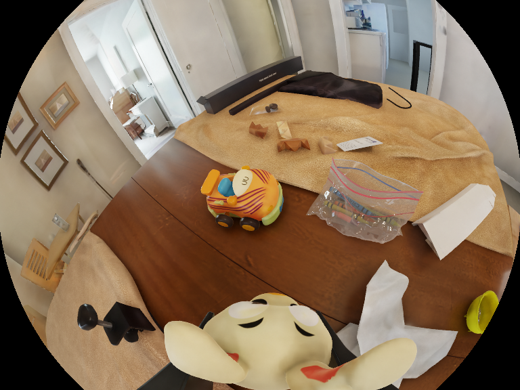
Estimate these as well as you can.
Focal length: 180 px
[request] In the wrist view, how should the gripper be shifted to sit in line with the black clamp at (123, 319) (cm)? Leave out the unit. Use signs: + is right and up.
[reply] -18.1, -10.5
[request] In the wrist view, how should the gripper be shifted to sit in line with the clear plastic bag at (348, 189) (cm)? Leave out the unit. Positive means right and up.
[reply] 10.2, 5.6
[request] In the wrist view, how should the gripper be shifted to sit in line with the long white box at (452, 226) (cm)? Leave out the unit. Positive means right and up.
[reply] 25.2, 1.5
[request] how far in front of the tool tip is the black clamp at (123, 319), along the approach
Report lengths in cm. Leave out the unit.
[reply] 5.8
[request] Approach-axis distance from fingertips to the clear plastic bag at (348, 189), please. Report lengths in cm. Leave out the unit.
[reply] 12.9
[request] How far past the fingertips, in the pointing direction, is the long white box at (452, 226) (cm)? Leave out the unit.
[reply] 6.4
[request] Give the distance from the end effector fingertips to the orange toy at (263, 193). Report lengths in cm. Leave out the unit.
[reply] 17.9
